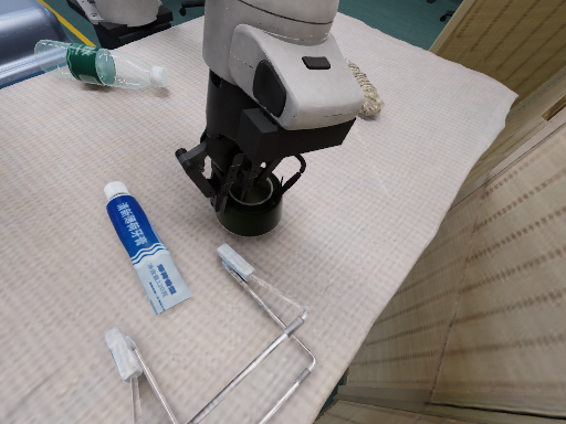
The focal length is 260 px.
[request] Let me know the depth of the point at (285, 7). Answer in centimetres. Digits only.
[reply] 16
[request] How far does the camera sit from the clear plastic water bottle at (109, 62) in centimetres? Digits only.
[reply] 46
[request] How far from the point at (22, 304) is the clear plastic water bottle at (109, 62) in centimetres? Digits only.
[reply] 41
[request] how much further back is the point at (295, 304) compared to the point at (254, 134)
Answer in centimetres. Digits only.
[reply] 5
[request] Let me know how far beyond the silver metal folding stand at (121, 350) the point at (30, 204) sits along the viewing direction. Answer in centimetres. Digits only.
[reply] 11
